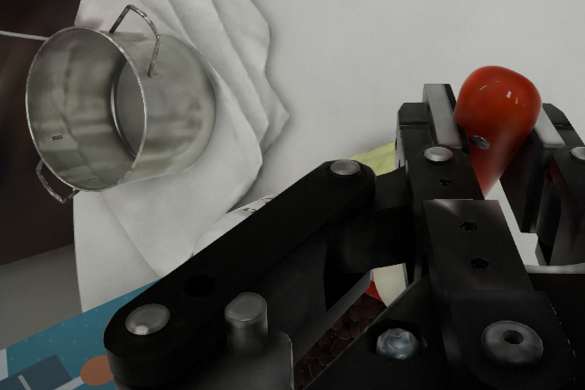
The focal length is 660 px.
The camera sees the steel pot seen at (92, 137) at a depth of 17 in.
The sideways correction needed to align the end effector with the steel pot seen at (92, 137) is 8 in left.
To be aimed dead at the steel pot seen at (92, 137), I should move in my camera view down.
